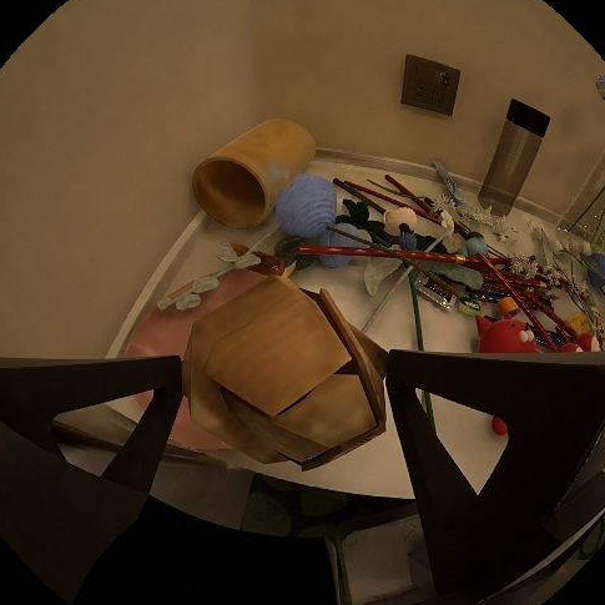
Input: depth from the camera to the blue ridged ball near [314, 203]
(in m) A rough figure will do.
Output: 0.23 metres
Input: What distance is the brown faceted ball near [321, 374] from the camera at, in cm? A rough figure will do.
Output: 6 centimetres
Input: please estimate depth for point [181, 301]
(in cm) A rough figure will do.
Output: 21 centimetres
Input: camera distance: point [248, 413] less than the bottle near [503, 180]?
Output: Yes
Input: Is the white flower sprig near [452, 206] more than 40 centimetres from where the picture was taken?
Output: No
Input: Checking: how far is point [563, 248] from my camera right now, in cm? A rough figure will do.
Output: 29 centimetres
